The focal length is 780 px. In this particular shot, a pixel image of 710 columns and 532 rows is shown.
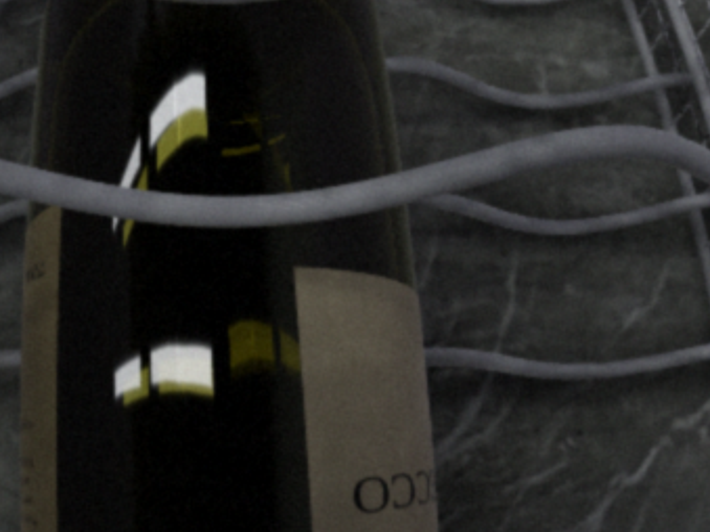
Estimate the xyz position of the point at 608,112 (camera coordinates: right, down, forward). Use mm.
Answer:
(82, -48, 238)

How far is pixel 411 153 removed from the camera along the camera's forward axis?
222mm

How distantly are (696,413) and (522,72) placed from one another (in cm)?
11.6

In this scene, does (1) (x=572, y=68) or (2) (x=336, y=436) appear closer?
(2) (x=336, y=436)

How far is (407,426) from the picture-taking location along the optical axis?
0.122 m

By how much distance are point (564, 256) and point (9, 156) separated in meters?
0.161

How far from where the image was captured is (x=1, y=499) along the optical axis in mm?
171

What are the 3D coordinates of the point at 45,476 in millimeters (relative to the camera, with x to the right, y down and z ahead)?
(-47, 33, 110)

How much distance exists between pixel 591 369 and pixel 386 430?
9.9cm

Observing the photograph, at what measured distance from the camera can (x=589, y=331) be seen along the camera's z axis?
0.684 ft

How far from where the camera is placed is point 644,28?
0.834ft

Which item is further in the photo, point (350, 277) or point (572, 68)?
point (572, 68)

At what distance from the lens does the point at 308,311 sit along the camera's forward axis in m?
0.113

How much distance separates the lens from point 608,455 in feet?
0.644

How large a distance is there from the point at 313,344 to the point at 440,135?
5.03 inches

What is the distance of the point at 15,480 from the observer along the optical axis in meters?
0.173
